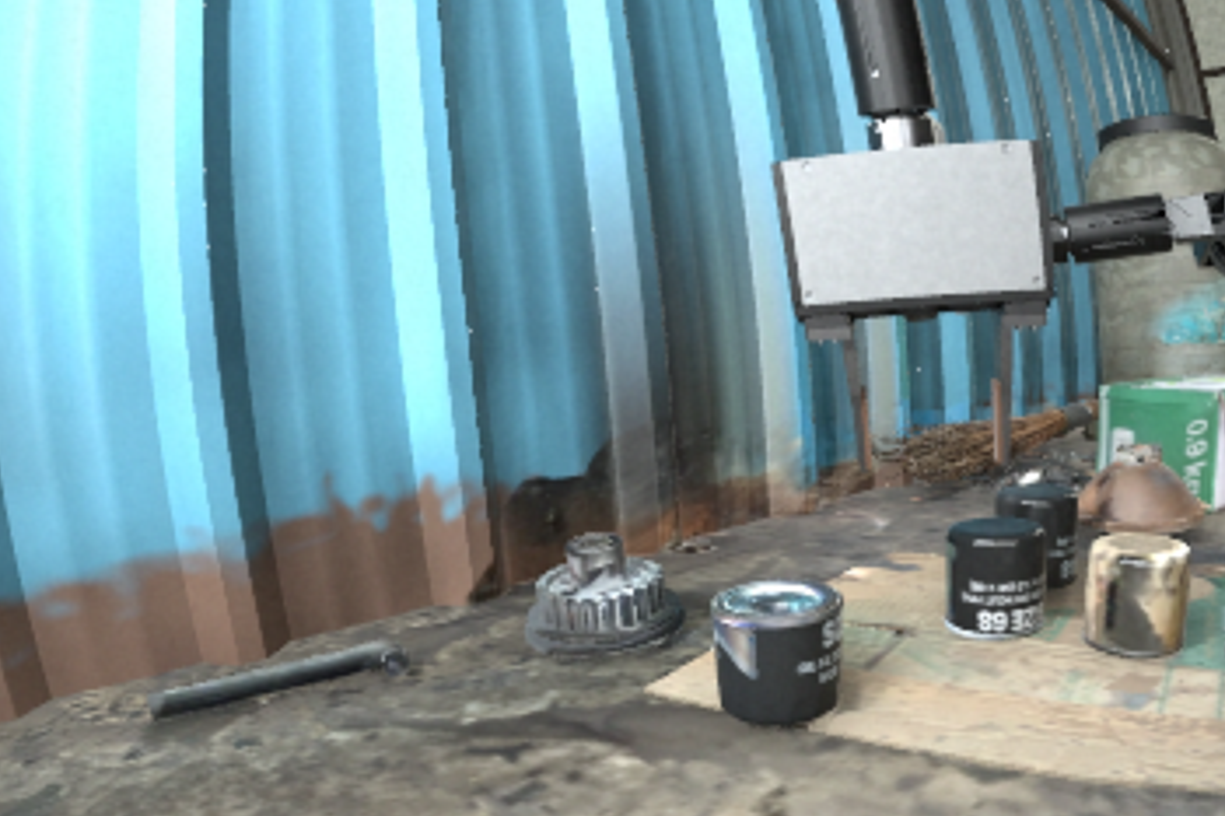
1. What's the minimum gripper opening that fits around the grey gear pulley at 617,625?
about 100 millimetres
2. Hey, how wide's the black oil filter at 782,684?
about 64 millimetres
3. the worn oil filter at 1142,593 vs the grey gear pulley at 617,625, which is further away
the grey gear pulley
